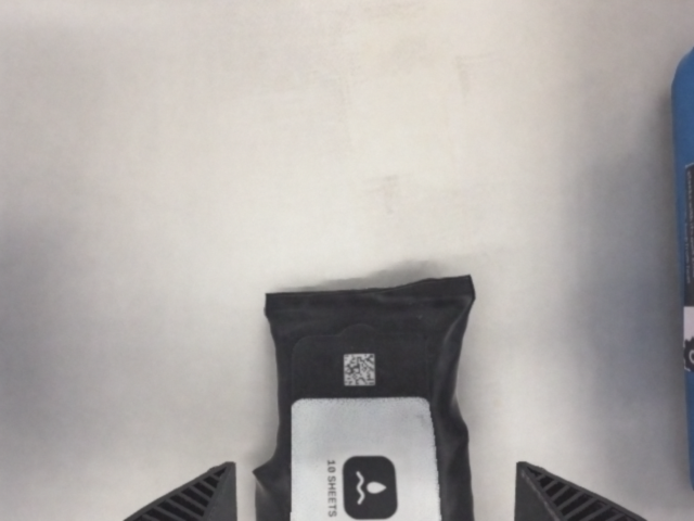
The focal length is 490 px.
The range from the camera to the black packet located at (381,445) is eighteen centimetres.
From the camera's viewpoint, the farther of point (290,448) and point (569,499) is point (290,448).
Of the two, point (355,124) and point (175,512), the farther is point (355,124).
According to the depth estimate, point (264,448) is twenty centimetres from the camera.
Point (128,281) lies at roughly twenty-one centimetres from the camera.
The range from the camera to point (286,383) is nineteen centimetres.
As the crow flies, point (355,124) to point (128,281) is twelve centimetres.
